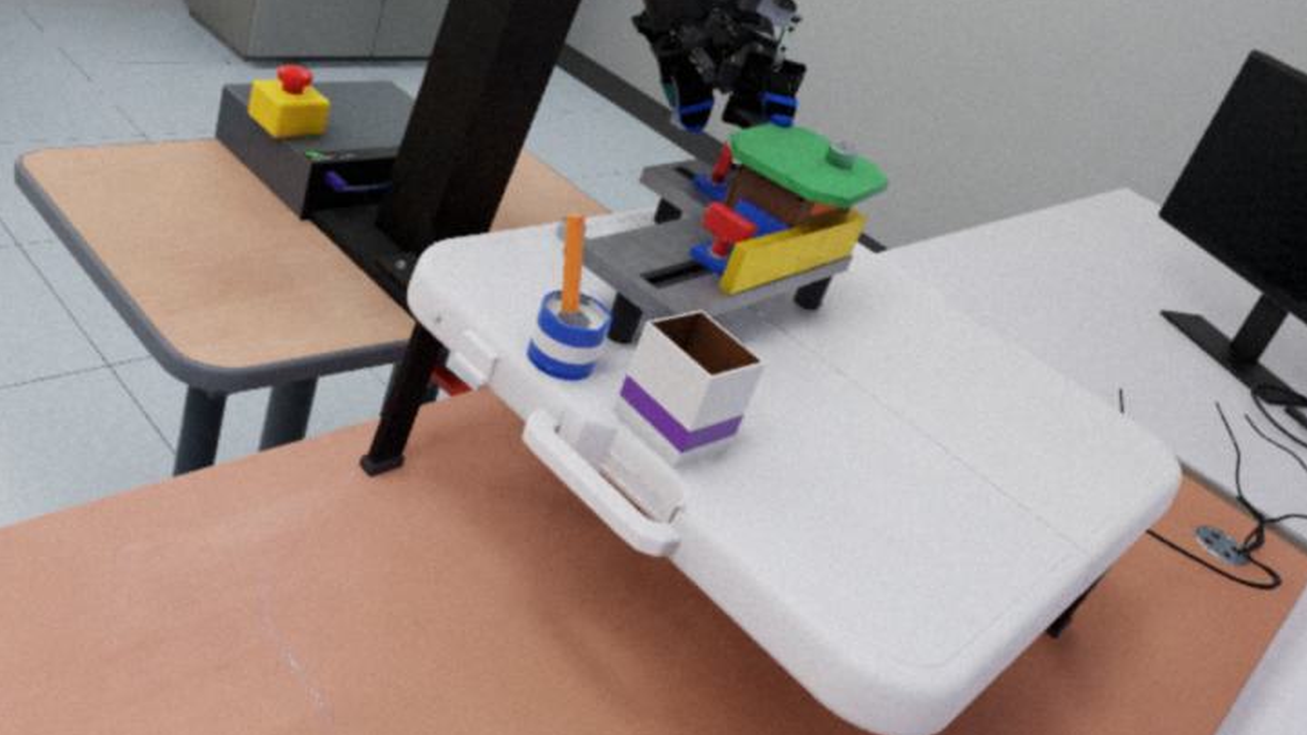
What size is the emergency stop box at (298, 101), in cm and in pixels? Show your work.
Actual size ~ 9.1 cm
Opposite edges: (249, 101), (329, 101)
Size in the image = 329 - 249 = 80 px
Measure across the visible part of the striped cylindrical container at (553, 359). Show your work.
Actual size ~ 5.2 cm
Opposite edges: (534, 324), (603, 347)
Size in the image = sqrt((603 - 534)**2 + (347 - 324)**2) = 73 px
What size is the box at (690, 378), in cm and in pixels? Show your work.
Actual size ~ 9.9 cm
Opposite edges: (658, 454), (715, 322)
Size in the image = sqrt((715 - 658)**2 + (454 - 322)**2) = 144 px
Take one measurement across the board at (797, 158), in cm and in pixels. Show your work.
Actual size ~ 12.5 cm
Opposite edges: (741, 129), (870, 197)
Size in the image = sqrt((870 - 741)**2 + (197 - 129)**2) = 146 px
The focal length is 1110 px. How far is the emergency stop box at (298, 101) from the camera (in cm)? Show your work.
Distance from the camera = focal length * actual size / size in the image = 1110 * 9.1 / 80 = 126.3 cm
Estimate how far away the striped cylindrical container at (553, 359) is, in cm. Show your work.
Distance from the camera = focal length * actual size / size in the image = 1110 * 5.2 / 73 = 79.1 cm
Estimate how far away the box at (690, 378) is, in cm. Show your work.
Distance from the camera = focal length * actual size / size in the image = 1110 * 9.9 / 144 = 76.3 cm
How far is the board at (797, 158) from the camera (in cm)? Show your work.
Distance from the camera = focal length * actual size / size in the image = 1110 * 12.5 / 146 = 95.0 cm
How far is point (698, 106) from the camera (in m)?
0.921
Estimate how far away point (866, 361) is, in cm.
96.8
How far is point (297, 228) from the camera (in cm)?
125.5
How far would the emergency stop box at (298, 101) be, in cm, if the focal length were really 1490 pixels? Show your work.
Distance from the camera = focal length * actual size / size in the image = 1490 * 9.1 / 80 = 169.5 cm
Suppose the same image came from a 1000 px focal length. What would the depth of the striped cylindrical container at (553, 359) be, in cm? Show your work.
Distance from the camera = focal length * actual size / size in the image = 1000 * 5.2 / 73 = 71.2 cm
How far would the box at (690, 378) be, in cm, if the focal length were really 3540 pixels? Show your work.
Distance from the camera = focal length * actual size / size in the image = 3540 * 9.9 / 144 = 243.4 cm
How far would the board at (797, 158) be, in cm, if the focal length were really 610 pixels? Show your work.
Distance from the camera = focal length * actual size / size in the image = 610 * 12.5 / 146 = 52.2 cm
